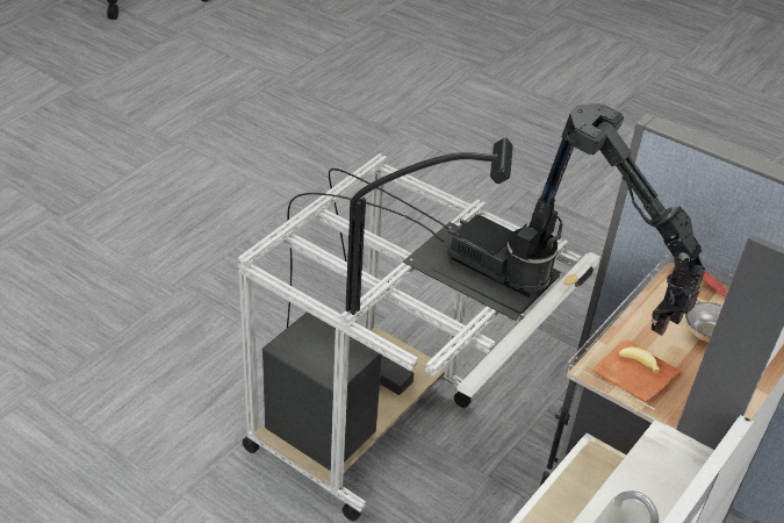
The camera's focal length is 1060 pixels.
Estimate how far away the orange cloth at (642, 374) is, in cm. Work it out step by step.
Physical size: about 11.1 cm
Edges: (608, 354), (664, 387)
Apparent size = sqrt((664 - 608)^2 + (387 - 354)^2) = 65 px
Depth = focal length * physical size / apparent size = 1060 * 11.1 / 65 = 181.0 cm
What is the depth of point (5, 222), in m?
3.130
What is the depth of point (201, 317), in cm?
284.0
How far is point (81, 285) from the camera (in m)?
2.933
